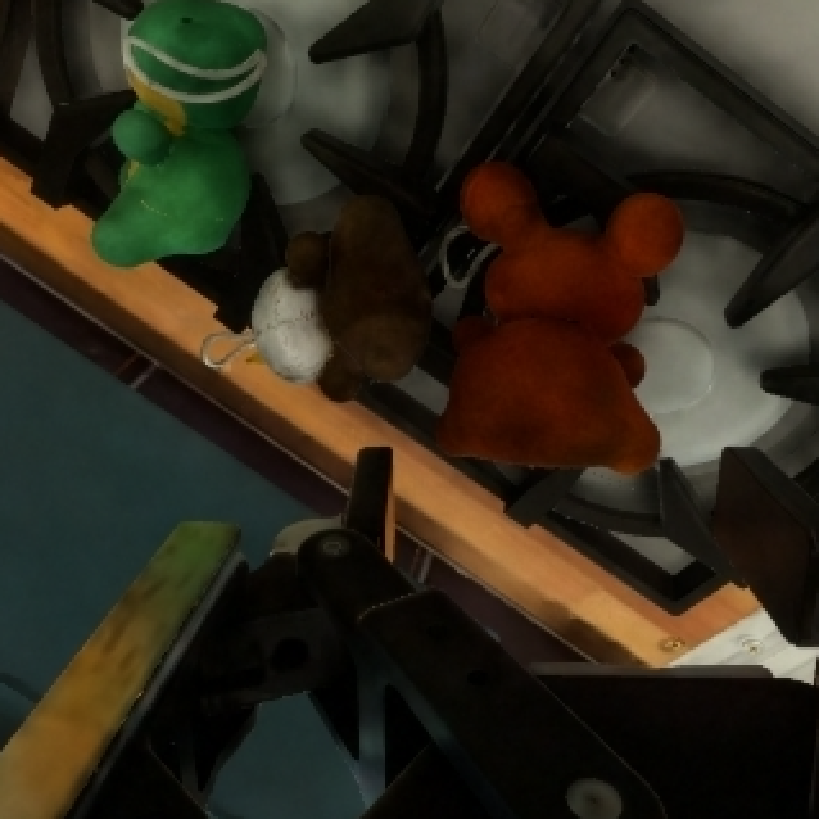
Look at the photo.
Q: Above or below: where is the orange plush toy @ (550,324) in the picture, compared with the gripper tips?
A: In the picture, the orange plush toy @ (550,324) is above the gripper tips.
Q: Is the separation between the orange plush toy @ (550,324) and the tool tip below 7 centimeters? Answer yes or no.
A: Yes
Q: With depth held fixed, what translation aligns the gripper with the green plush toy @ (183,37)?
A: About 8.2 centimeters to the left and 9.1 centimeters up.
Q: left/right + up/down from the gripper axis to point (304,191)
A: The alignment correction needed for point (304,191) in the gripper's own frame is 6.3 centimeters to the left and 5.4 centimeters up.
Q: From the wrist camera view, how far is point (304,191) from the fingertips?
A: About 10.9 centimeters straight-line.
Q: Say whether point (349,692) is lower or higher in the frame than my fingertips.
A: In the frame, point (349,692) appears lower than the fingertips.
